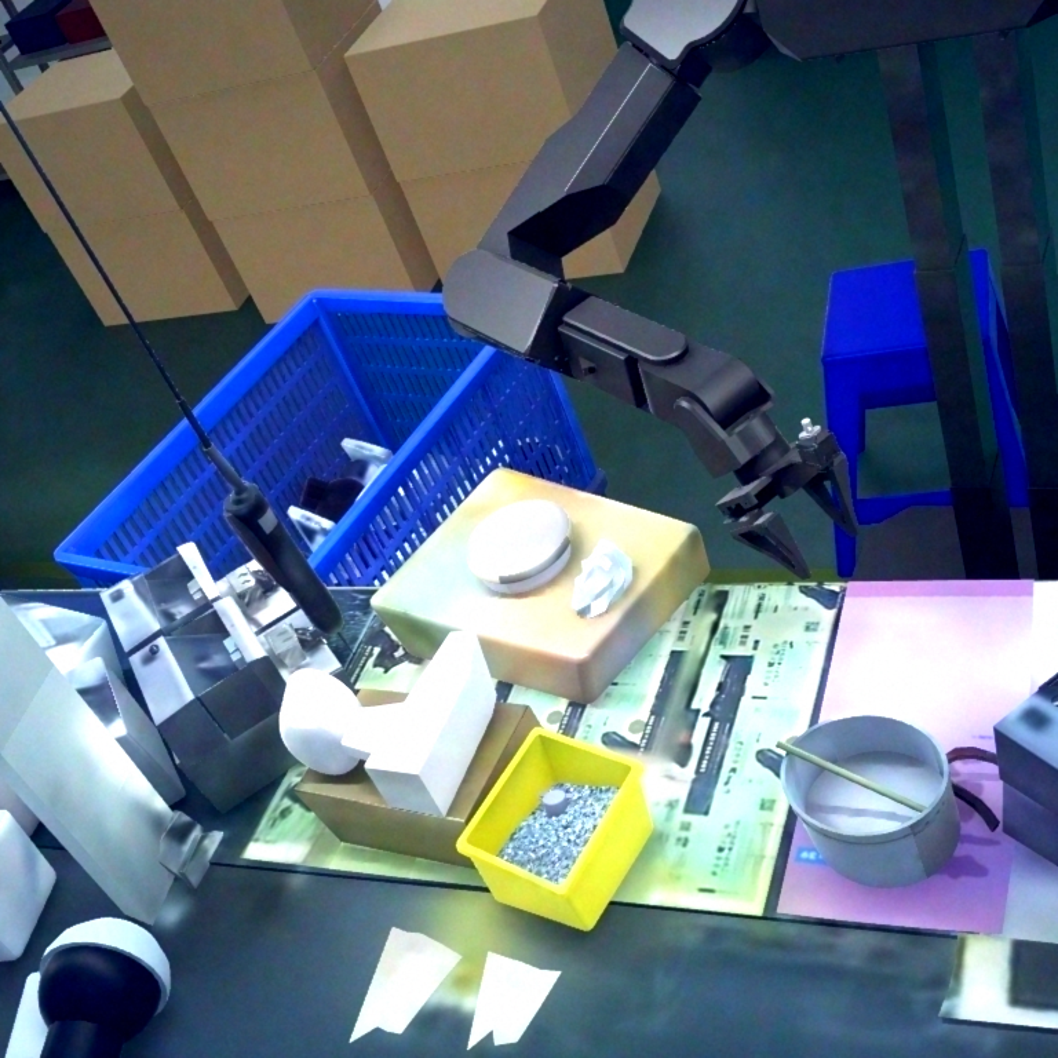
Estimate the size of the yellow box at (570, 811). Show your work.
True span ≈ 16.4 cm
Edge pixels: (511, 906), (608, 751)
Apparent span = sqrt((608 - 511)^2 + (906 - 751)^2) = 183 px
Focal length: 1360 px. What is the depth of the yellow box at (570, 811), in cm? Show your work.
Depth = focal length * true span / apparent span = 1360 * 16.4 / 183 = 121.9 cm
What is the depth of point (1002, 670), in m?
1.253
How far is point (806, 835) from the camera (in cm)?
119.0
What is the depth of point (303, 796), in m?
1.320
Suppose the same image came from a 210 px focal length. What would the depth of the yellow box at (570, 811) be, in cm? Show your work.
Depth = focal length * true span / apparent span = 210 * 16.4 / 183 = 18.8 cm
